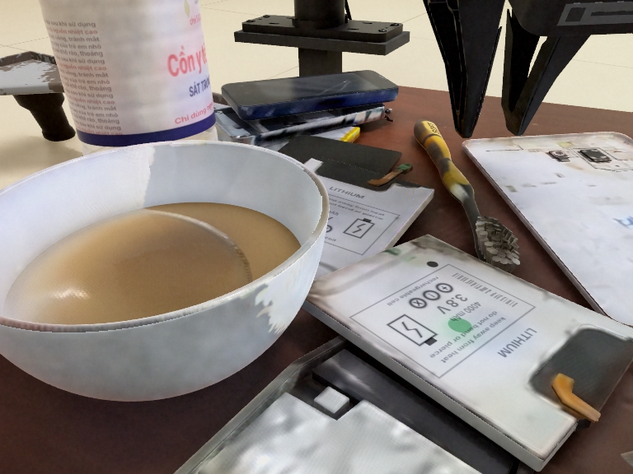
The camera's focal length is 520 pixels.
the point at (38, 43) depth (from camera) ... 1127 mm
depth of the black phone at (262, 96) ... 353 mm
shallower of the white bowl at (116, 303) and the white battery at (436, 291) ... the white bowl
